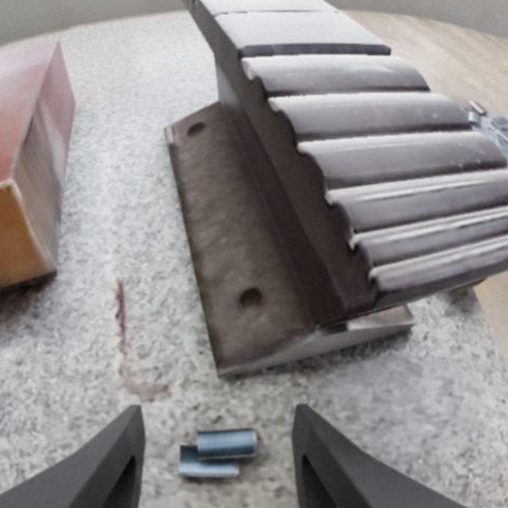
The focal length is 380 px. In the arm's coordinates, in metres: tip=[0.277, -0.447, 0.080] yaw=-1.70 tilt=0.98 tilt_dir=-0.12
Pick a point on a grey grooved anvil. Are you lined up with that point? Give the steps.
Grey grooved anvil: at (269, 176)
Spot straight below the gripper: (219, 445)
Offset right in the picture ≈ 0.026 m
Offset up in the picture ≈ 0.112 m
Picture right, in the arm's axes = (cos(yaw), sin(yaw)) = (cos(-1.70), sin(-1.70)) = (-0.129, -0.992)
Picture up, in the arm's axes = (-sin(yaw), cos(yaw)) = (0.992, -0.129)
Move = offset right * picture right + offset up * picture up = 0.026 * (-0.129, -0.992) + 0.112 * (0.992, -0.129) = (0.108, -0.040) m
New position = tip + move = (0.277, -0.447) + (0.108, -0.040) = (0.385, -0.487) m
Length of the move = sqrt(0.108^2 + (-0.040)^2) = 0.115 m
Lined up (within 0.02 m)? 0.115 >= 0.02, so no
